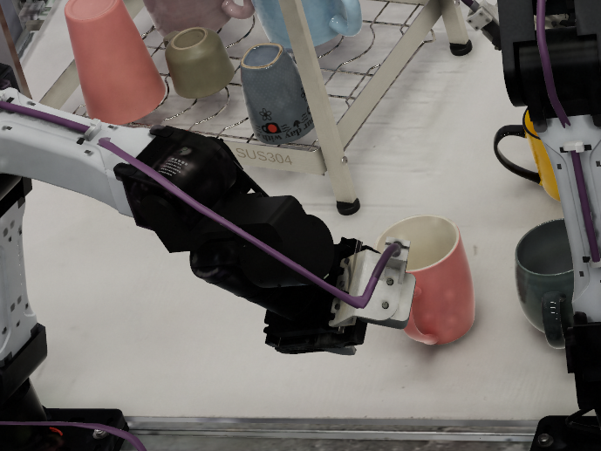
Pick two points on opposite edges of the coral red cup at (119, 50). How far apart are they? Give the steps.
True size ≈ 7.6 cm
Edges: (77, 70), (143, 39)
Apparent size = √((143 - 77)² + (70 - 39)²) = 73 px
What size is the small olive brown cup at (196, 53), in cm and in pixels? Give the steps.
True size ≈ 7.7 cm
Edges: (189, 27), (209, 95)
Apparent size = √((209 - 189)² + (95 - 27)²) = 71 px
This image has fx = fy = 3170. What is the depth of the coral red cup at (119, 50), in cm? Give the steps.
Distance from the camera = focal length × true size / apparent size = 3170 × 7.6 / 73 = 330.0 cm
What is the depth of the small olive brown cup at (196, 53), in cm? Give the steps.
Distance from the camera = focal length × true size / apparent size = 3170 × 7.7 / 71 = 343.8 cm
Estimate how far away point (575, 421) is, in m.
2.815
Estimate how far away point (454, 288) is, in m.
2.933
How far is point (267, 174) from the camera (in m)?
3.275
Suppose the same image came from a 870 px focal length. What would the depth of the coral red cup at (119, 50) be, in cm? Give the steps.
Distance from the camera = focal length × true size / apparent size = 870 × 7.6 / 73 = 90.6 cm
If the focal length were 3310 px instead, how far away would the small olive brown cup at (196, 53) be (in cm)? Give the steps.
Distance from the camera = focal length × true size / apparent size = 3310 × 7.7 / 71 = 359.0 cm
